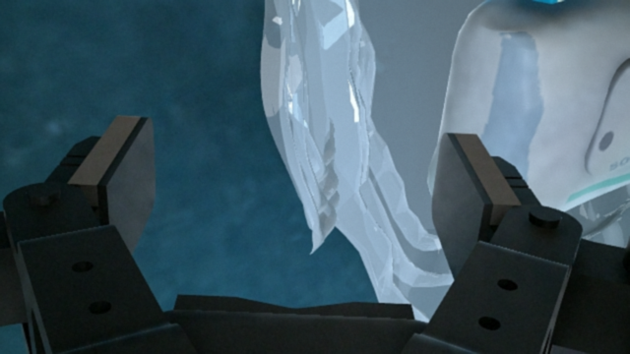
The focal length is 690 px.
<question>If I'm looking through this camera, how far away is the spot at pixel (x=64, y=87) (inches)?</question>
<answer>9.9 inches.</answer>
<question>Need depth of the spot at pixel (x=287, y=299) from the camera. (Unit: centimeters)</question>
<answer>34.7 centimeters.</answer>
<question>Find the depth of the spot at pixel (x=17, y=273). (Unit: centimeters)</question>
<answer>10.7 centimeters.</answer>
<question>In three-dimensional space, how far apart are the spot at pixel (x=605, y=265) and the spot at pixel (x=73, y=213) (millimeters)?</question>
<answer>84 millimeters.</answer>
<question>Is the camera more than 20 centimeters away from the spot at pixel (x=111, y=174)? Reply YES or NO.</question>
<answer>NO.</answer>
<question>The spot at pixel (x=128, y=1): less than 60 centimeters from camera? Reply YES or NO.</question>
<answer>YES.</answer>
